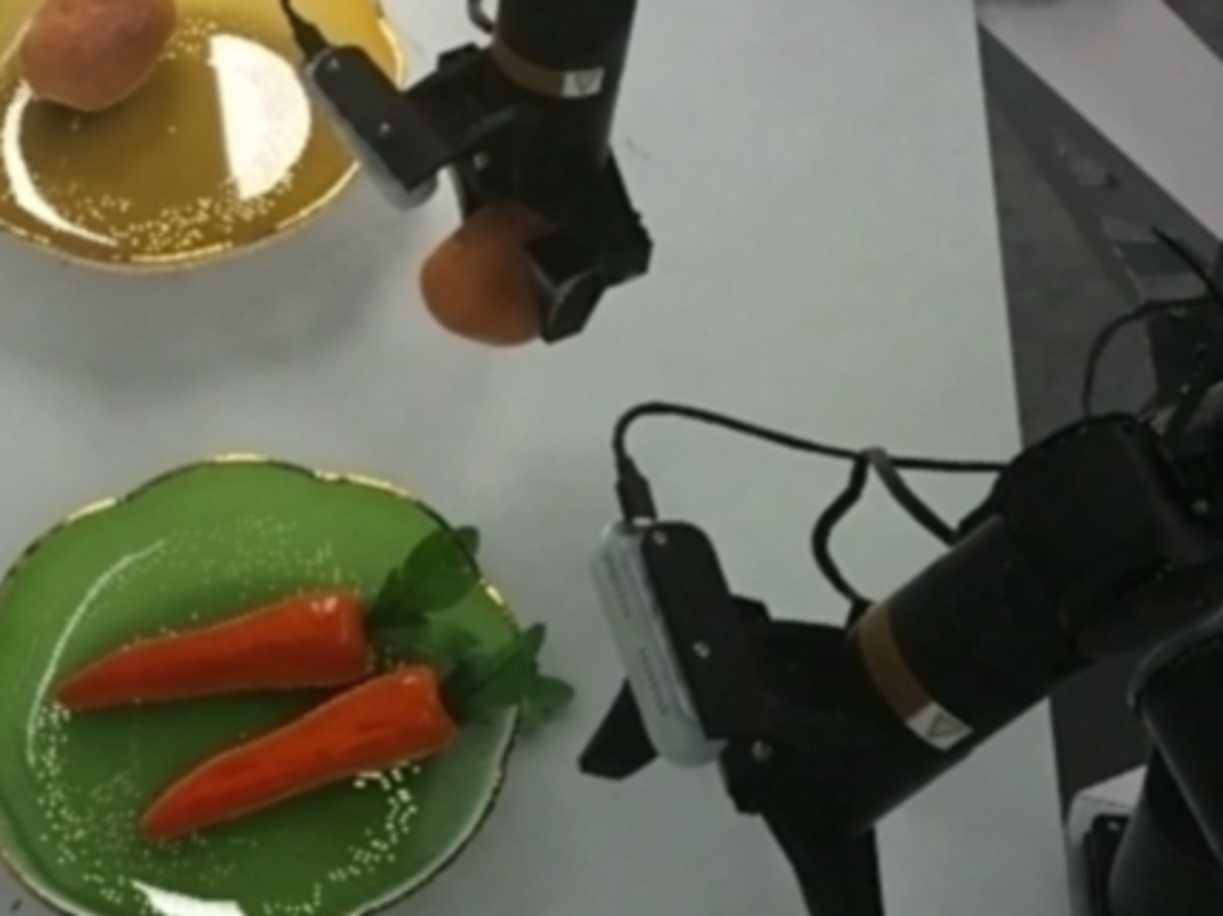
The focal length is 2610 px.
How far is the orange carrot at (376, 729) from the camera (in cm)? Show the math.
Actual size ≈ 17.5 cm
Edges: (153, 805), (540, 674)
Size in pixels = √((540 − 153)² + (805 − 674)²) = 409 px
Depth = focal length × actual size ÷ size in pixels = 2610 × 17.5 ÷ 409 = 111.7 cm
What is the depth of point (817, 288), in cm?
130.3
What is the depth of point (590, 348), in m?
1.283
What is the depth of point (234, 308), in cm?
130.2
